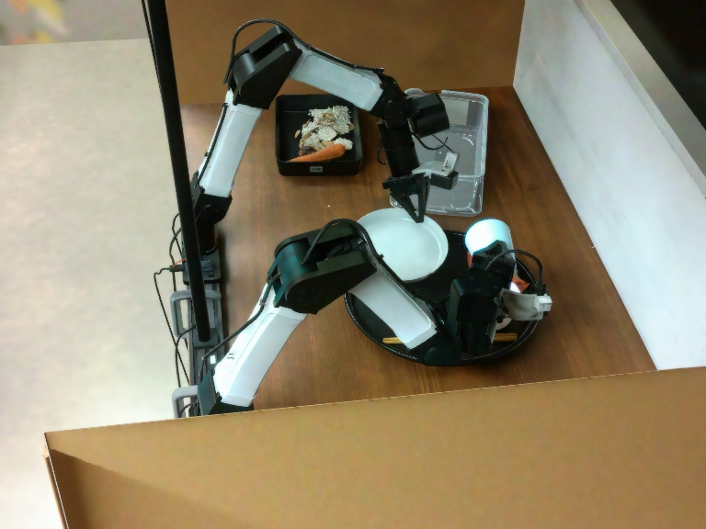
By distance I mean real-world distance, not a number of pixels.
distance the point at (374, 71) to the point at (497, 175) = 0.5 m.
the point at (392, 84) depth estimate = 1.8 m.
closer to viewer the point at (230, 229) vs the point at (256, 444) = The point at (256, 444).
proximity winner the point at (497, 175) vs the point at (267, 499) = The point at (267, 499).
the point at (374, 71) depth estimate = 1.8 m.
